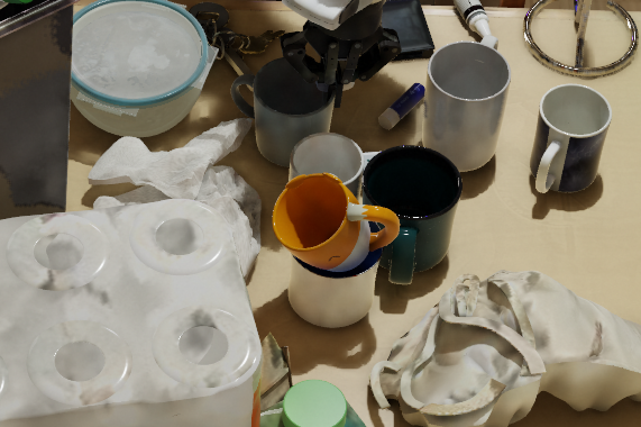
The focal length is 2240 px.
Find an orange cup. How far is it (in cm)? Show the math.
Position in the image: (317, 212)
Edges: (280, 194), (372, 251)
Size in pixels = sqrt((372 - 280)**2 + (251 - 194)**2) = 108 px
True size ~ 11.2 cm
Depth = focal length * true size / size in pixels = 2240 * 11.2 / 108 = 232.3 cm
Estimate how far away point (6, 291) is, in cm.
193.0
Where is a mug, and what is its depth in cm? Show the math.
Position in the image: (577, 121)
Edges: (561, 191), (580, 84)
Size in pixels = sqrt((580 - 561)**2 + (191 - 84)**2) = 109 px
True size ~ 11.9 cm
Depth = focal length * true size / size in pixels = 2240 * 11.9 / 109 = 244.6 cm
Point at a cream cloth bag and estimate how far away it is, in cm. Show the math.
Position in the image: (449, 345)
Edges: (372, 394), (623, 318)
Size in pixels = sqrt((623 - 372)**2 + (394 - 318)**2) = 262 px
True size ~ 26.1 cm
Depth = focal length * true size / size in pixels = 2240 * 26.1 / 262 = 223.1 cm
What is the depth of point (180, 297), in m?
1.94
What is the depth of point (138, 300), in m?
1.94
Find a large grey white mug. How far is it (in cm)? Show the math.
Position in the image: (458, 71)
Edges: (424, 98), (506, 106)
Size in pixels = sqrt((506 - 424)**2 + (106 - 98)**2) = 82 px
True size ~ 8.8 cm
Depth = focal length * true size / size in pixels = 2240 * 8.8 / 82 = 240.4 cm
